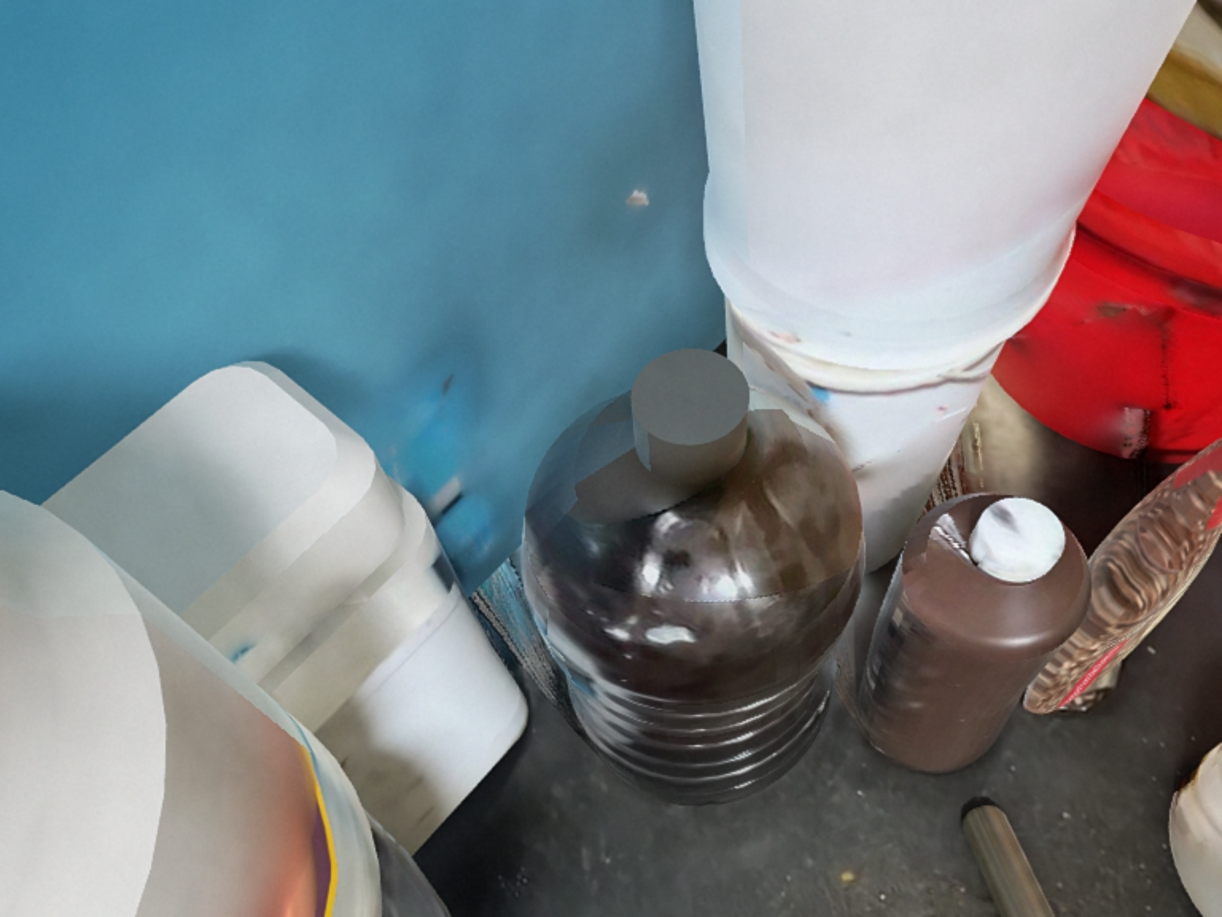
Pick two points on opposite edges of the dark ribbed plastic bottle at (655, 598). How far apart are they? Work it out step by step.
Physical span ≈ 13.3 cm
Edge pixels: (528, 603), (860, 590)
Span in the image = √((860 − 528)² + (603 − 590)²) = 332 px
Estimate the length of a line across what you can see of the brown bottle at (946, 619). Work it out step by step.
Physical span ≈ 7.3 cm
Edge pixels: (892, 579), (1031, 681)
Span in the image = √((1031 − 892)² + (681 − 579)²) = 172 px
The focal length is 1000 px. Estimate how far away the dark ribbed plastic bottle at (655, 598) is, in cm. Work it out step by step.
Distance from the camera = focal length × physical span / span in the image = 1000 × 13.3 / 332 = 40.1 cm
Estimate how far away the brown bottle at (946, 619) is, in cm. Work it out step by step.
Distance from the camera = focal length × physical span / span in the image = 1000 × 7.3 / 172 = 42.4 cm
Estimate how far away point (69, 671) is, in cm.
17.5
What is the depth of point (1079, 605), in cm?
40.3
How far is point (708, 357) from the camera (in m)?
0.339
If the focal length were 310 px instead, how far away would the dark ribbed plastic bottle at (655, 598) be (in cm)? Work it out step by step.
Distance from the camera = focal length × physical span / span in the image = 310 × 13.3 / 332 = 12.4 cm
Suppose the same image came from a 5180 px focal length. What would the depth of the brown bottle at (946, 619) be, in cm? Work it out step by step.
Distance from the camera = focal length × physical span / span in the image = 5180 × 7.3 / 172 = 219.8 cm
